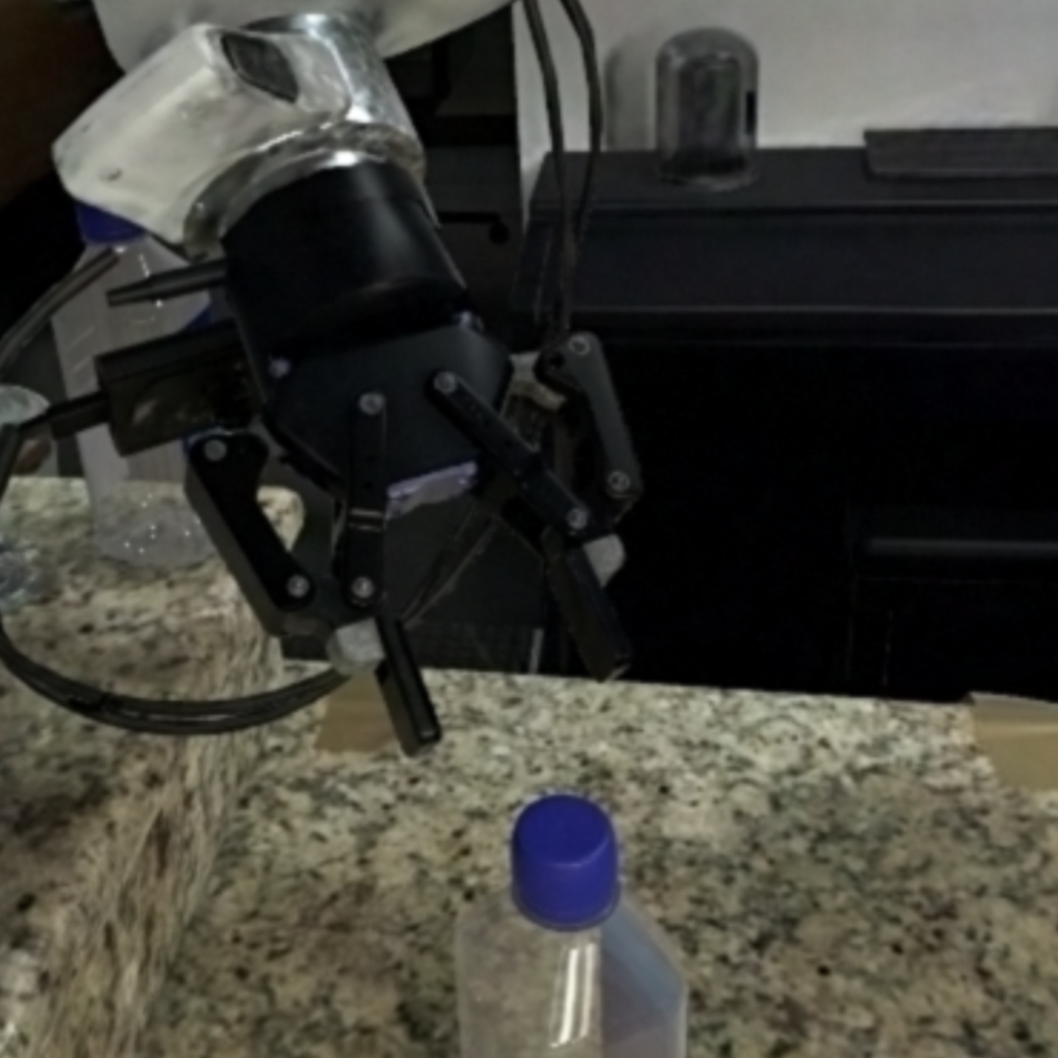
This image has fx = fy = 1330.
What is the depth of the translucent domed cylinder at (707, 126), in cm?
151.8
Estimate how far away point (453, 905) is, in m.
0.58
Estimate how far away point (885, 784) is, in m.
0.63
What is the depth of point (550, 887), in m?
0.37
